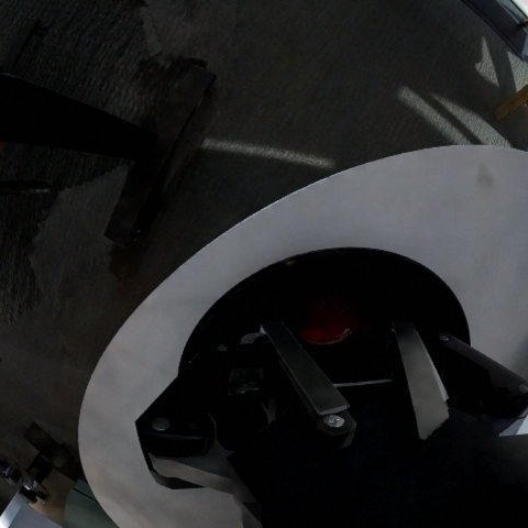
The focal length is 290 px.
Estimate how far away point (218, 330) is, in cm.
17.8
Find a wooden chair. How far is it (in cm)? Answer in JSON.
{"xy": [514, 101], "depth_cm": 66.9}
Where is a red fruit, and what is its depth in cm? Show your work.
Position in the image: (323, 317)
Edges: (326, 268), (326, 345)
Apparent size = 345 - 268 = 77 px
Actual size ≈ 4.5 cm
Depth = focal length * actual size / apparent size = 290 * 4.5 / 77 = 16.9 cm
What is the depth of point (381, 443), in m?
0.06
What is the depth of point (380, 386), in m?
0.09
